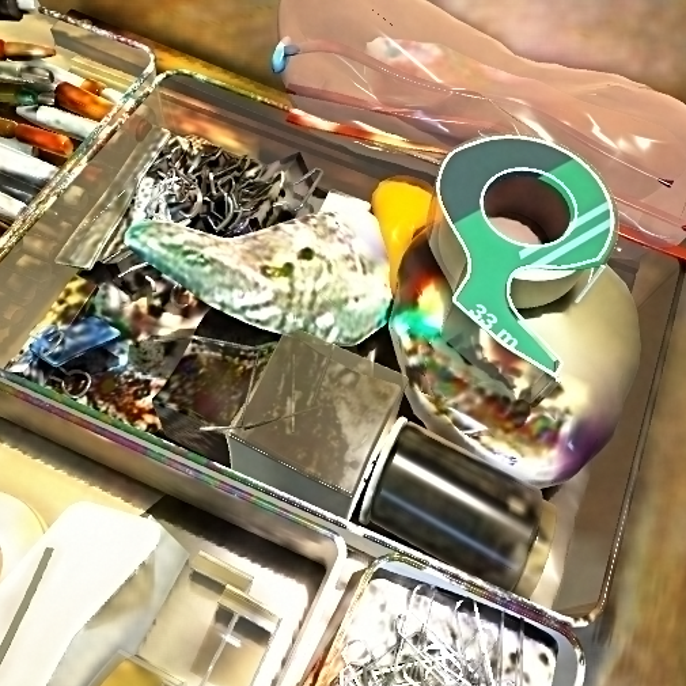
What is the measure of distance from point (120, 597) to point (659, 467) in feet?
0.517

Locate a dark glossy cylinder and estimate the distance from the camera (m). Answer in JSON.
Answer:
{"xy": [448, 516], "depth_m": 0.190}

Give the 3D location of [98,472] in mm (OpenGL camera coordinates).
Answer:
(-93, -49, -235)

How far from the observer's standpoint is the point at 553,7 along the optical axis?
0.773ft

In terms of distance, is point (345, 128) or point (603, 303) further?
point (345, 128)

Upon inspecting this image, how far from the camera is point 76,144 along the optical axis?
284 mm

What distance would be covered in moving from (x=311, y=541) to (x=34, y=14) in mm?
257

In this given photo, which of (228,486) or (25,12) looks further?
(25,12)

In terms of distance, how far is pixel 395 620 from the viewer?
0.625ft

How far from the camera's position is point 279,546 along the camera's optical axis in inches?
8.93

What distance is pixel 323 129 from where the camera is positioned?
0.252m

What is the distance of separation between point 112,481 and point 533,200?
0.618 feet

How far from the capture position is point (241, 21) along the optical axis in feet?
0.992

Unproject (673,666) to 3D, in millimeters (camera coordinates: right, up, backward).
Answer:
(73, -71, -135)

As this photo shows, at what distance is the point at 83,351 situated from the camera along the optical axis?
0.731 ft

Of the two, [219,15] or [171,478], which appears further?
[219,15]

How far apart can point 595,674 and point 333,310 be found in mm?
136

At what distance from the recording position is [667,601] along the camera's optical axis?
0.149 metres
